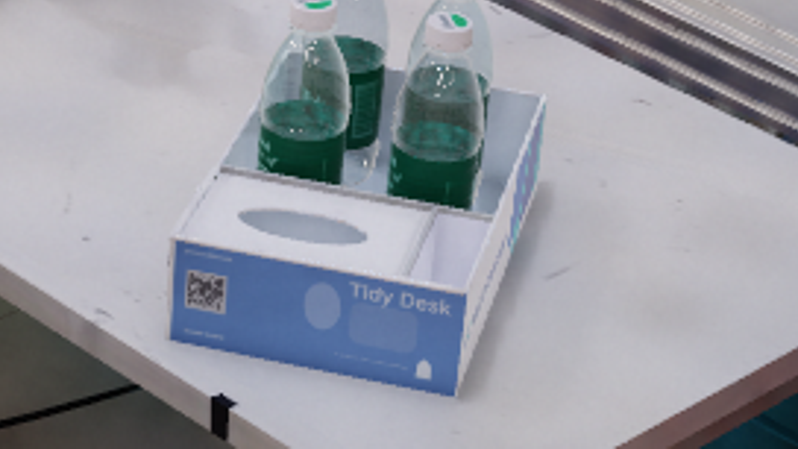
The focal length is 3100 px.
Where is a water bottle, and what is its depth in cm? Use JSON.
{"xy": [450, 95], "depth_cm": 209.9}
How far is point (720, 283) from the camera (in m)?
2.19
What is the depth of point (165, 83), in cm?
240.9
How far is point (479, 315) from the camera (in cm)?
208.3
